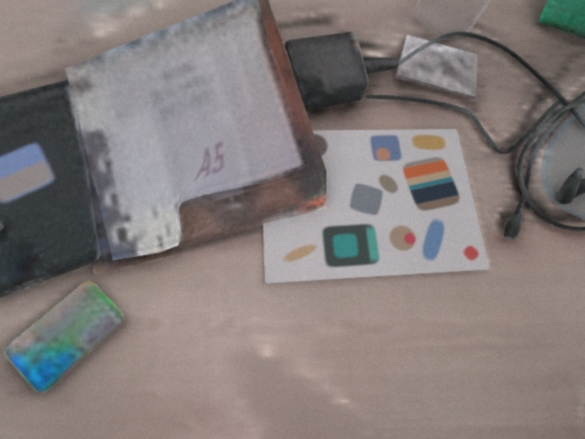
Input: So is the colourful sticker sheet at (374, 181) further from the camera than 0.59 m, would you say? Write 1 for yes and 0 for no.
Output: 0
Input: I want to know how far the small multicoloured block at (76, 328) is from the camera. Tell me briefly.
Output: Roughly 0.330 m from the viewpoint.
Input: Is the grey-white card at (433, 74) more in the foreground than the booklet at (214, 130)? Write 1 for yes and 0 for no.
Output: 0
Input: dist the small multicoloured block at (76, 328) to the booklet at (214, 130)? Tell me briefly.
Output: Close to 0.198 m.
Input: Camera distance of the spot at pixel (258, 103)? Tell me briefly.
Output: It's about 0.377 m away.
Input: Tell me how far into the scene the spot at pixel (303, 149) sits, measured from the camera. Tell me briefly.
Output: Its depth is about 0.372 m.
